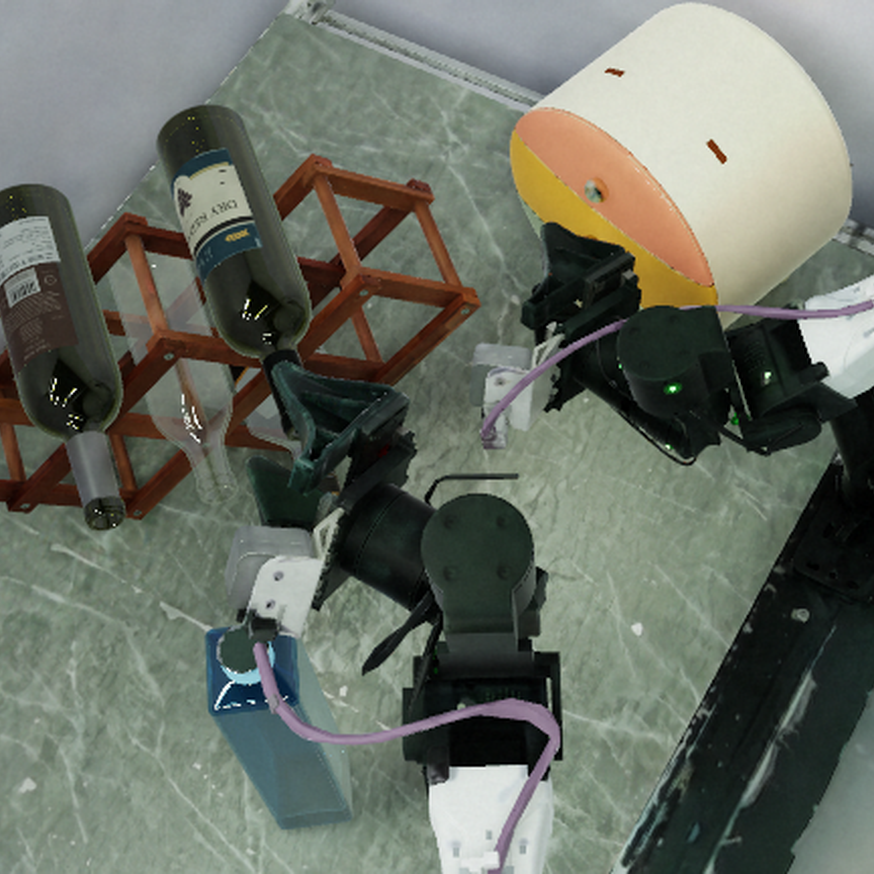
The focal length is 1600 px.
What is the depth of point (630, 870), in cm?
121.6
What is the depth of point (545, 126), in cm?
128.5
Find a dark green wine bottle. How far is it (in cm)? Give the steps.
Position in the image: (71, 344)
Edge pixels: (12, 370), (111, 344)
Size in the image = sqrt((111 - 12)^2 + (370 - 344)^2) = 102 px
Actual size ≈ 7.4 cm
Distance from the camera = focal length * actual size / size in the image = 1600 * 7.4 / 102 = 116.1 cm
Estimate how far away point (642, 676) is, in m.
1.291
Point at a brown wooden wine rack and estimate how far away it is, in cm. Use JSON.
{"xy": [5, 411], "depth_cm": 119.8}
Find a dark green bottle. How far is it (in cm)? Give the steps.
Position in the image: (229, 257)
Edge pixels: (203, 289), (294, 255)
Size in the image = sqrt((294 - 203)^2 + (289 - 255)^2) = 97 px
Actual size ≈ 7.3 cm
Distance from the camera = focal length * actual size / size in the image = 1600 * 7.3 / 97 = 120.4 cm
